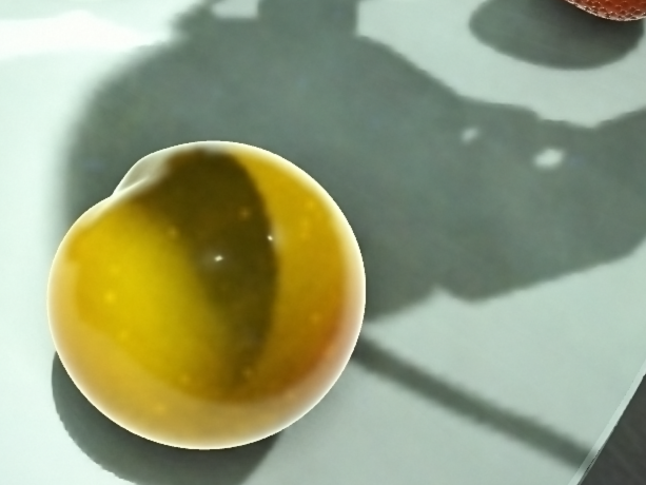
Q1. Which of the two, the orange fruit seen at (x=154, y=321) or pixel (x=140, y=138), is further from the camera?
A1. Pixel (x=140, y=138).

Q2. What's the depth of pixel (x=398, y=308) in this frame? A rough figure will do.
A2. 21 cm.

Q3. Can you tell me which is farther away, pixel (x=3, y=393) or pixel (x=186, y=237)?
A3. Pixel (x=3, y=393).

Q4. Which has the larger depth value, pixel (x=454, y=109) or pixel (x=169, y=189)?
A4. Pixel (x=454, y=109).

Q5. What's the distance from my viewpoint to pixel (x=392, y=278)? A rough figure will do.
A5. 22 cm.

